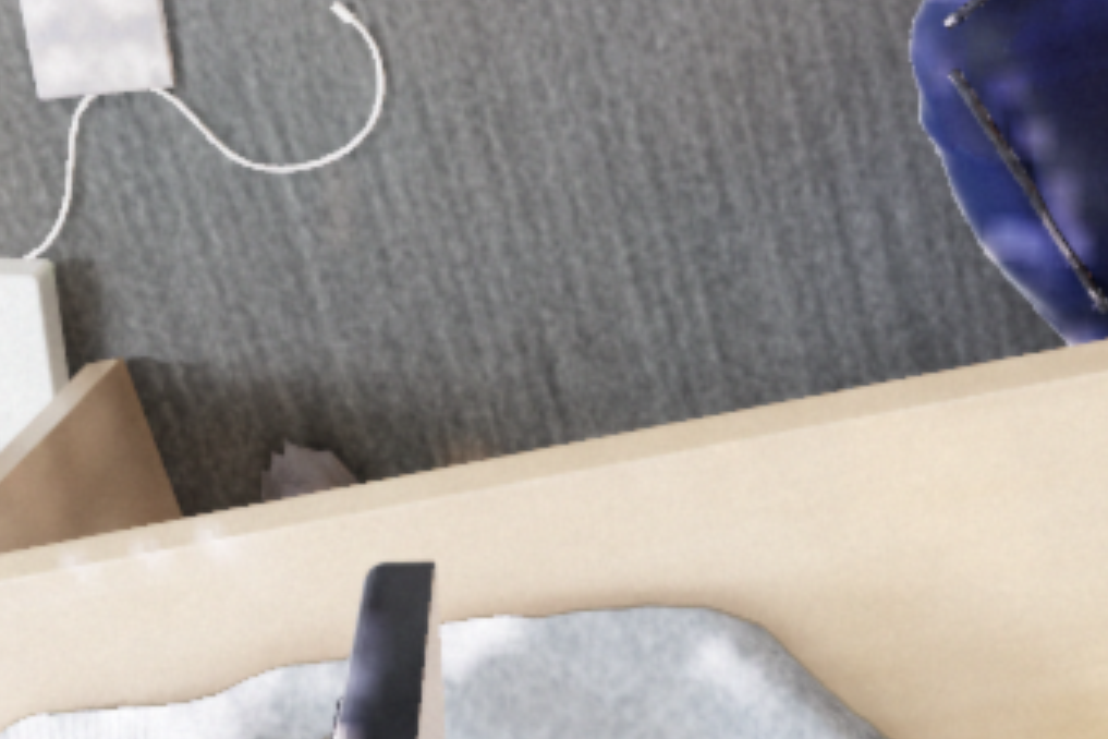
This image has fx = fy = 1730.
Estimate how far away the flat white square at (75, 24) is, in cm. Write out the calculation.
True span ≈ 11.0 cm
Edge pixels: (26, 31), (163, 13)
Apparent span = √((163 - 26)² + (31 - 13)²) = 138 px
Depth = focal length · true span / apparent span = 1730 · 11.0 / 138 = 137.9 cm
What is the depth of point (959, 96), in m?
1.161
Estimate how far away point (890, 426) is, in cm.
59.3
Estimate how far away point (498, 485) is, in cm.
61.5
